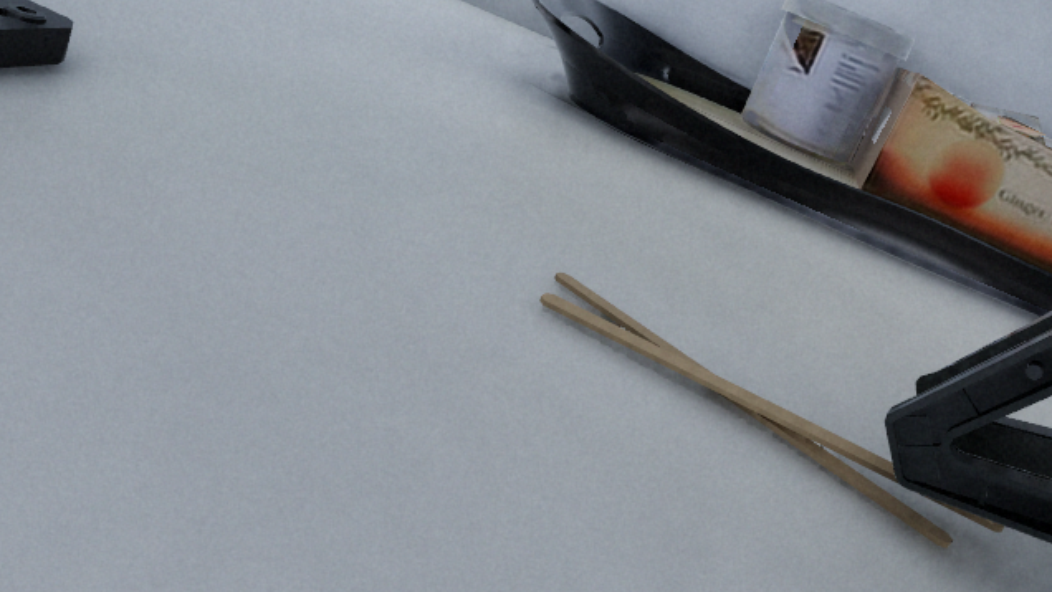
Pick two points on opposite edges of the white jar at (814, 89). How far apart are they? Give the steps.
True size ≈ 8.0 cm
Endpoints: (762, 66), (873, 115)
Apparent size = √((873 − 762)² + (115 − 66)²) = 121 px
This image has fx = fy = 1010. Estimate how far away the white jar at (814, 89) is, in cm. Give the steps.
Distance from the camera = focal length × true size ÷ apparent size = 1010 × 8.0 ÷ 121 = 66.8 cm
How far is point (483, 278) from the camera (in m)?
0.239
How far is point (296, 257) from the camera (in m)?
0.209
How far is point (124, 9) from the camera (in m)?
0.344
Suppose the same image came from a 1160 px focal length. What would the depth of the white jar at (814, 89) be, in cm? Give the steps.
Distance from the camera = focal length × true size ÷ apparent size = 1160 × 8.0 ÷ 121 = 76.7 cm
